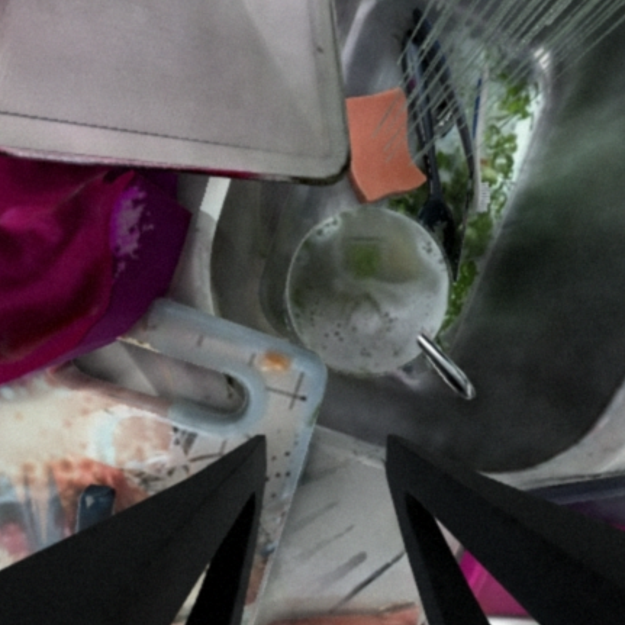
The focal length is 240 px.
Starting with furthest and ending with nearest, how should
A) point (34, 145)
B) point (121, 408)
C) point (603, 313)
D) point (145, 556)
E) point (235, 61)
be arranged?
1. point (603, 313)
2. point (121, 408)
3. point (235, 61)
4. point (34, 145)
5. point (145, 556)

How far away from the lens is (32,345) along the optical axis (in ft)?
0.246

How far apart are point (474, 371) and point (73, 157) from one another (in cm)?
35.6

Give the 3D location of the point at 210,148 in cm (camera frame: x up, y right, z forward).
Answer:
(6.0, -3.7, 8.4)

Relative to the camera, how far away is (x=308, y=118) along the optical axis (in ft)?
0.326

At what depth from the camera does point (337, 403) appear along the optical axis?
0.192 m

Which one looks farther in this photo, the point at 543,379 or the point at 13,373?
the point at 543,379

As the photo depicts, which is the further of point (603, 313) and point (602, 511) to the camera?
point (603, 313)

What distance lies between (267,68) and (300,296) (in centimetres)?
16.6

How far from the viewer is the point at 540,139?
0.970 feet

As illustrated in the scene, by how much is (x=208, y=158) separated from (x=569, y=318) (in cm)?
30.3

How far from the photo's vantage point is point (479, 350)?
28.9cm

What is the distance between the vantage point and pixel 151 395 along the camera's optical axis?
11.7 cm

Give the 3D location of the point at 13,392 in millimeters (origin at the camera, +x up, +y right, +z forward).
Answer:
(-35, -133, 104)

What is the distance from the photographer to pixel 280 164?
0.308 ft

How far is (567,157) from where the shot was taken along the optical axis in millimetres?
259

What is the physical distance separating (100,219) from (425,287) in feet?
0.838

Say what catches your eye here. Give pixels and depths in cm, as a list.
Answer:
- round container (392, 270): 24.3 cm
- silver metal handle (429, 347): 24.9 cm
